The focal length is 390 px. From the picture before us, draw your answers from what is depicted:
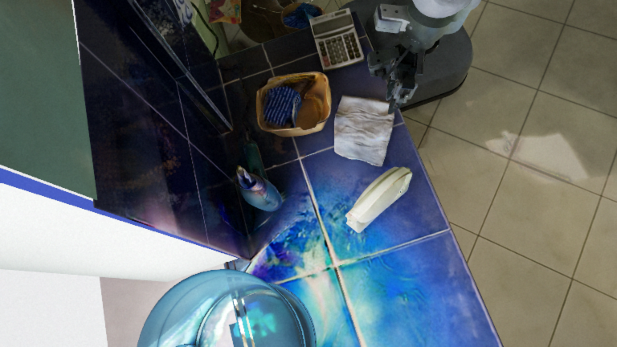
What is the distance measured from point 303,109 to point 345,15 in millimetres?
310

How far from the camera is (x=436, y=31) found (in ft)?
2.09

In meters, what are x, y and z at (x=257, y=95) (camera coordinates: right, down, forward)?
(-0.135, -0.208, 1.029)

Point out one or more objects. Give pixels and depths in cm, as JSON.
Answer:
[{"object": "blue tapered container", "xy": [248, 185], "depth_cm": 80.5}, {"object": "white desk calculator", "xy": [337, 37], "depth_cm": 113.6}, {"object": "blue striped packet", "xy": [284, 110], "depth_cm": 101.8}, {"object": "small white desk fan", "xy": [375, 202], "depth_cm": 79.1}, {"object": "basket", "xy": [305, 85], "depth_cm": 106.7}, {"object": "wrinkled cloth", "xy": [363, 124], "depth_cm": 105.0}]

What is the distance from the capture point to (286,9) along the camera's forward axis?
1.66m

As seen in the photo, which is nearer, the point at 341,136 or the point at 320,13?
the point at 341,136

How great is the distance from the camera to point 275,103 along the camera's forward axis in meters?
1.03

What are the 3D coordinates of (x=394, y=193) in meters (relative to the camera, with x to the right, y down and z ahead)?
(0.181, 0.043, 0.820)

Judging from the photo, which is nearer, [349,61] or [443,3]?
[443,3]

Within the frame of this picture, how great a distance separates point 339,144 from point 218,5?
1.11 m

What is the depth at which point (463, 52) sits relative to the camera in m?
1.75

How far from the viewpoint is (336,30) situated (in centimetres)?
113.9

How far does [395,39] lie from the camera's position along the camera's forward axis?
169.8 cm

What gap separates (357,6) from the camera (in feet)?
6.19

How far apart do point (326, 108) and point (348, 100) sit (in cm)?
8.4

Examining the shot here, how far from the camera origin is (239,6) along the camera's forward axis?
1740 mm

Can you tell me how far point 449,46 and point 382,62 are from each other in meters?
1.20

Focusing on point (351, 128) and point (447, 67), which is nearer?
point (351, 128)
